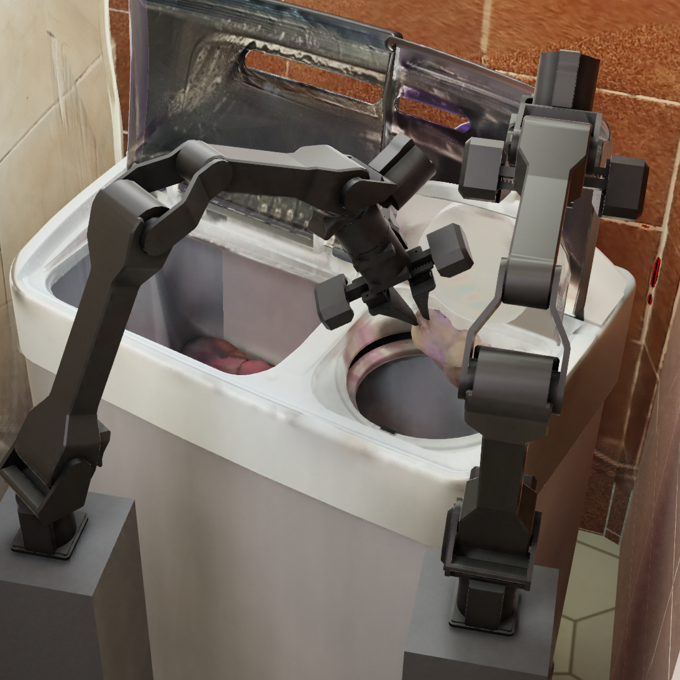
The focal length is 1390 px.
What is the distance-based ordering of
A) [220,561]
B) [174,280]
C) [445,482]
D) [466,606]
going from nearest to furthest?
1. [466,606]
2. [445,482]
3. [220,561]
4. [174,280]

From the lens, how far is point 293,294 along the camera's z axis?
6.762ft

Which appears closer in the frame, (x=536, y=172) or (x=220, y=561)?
(x=536, y=172)

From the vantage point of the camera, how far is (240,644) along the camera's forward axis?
6.463 ft

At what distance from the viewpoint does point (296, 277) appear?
2.039 meters

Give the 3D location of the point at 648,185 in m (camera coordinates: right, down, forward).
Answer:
(0.456, -0.228, 2.068)

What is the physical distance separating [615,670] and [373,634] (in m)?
0.577

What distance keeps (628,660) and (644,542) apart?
0.173 m

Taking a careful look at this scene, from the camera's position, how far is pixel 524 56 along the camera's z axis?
2.010 meters

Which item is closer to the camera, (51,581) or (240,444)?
(51,581)

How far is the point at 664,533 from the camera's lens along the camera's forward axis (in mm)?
1795

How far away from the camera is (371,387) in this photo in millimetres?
1796

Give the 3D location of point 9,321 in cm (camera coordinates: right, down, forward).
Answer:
(-48.7, -2.7, 204.1)

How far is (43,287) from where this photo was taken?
1.787 metres

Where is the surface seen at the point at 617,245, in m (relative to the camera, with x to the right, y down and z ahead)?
(0.427, -0.145, 2.147)

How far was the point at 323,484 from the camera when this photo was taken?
1.634m

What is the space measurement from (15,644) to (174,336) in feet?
2.498

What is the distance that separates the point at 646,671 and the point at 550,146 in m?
0.808

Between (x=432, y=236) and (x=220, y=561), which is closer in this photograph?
(x=432, y=236)

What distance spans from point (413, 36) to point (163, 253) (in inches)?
34.43

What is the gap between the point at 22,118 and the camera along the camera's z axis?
1959 mm

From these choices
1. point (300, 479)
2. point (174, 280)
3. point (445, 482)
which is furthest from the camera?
point (174, 280)

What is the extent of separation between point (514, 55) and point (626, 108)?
178 mm
